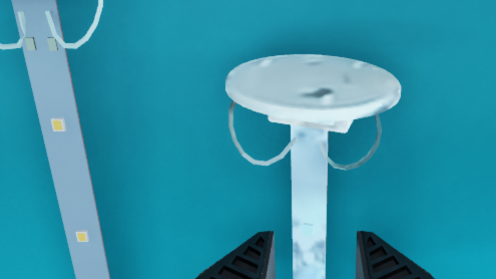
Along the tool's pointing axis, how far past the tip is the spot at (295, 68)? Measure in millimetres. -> 6 mm.
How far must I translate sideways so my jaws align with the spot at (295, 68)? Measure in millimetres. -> Left: 5 mm.
